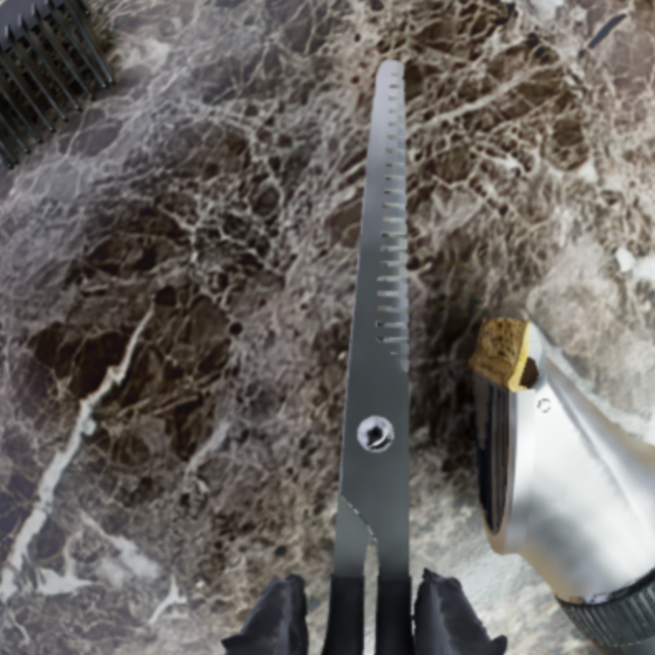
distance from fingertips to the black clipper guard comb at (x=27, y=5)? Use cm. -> ~17.9 centimeters.
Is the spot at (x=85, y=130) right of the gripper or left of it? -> Left.
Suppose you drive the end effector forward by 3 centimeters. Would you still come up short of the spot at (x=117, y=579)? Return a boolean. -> True
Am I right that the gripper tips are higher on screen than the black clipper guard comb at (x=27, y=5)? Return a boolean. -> False.
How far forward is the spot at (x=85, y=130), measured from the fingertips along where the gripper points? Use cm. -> ~10.0 centimeters.
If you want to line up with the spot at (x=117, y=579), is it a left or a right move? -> Left.
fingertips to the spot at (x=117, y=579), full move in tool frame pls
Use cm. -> 7.2 centimeters to the left, 4.8 centimeters down, 4.2 centimeters forward.
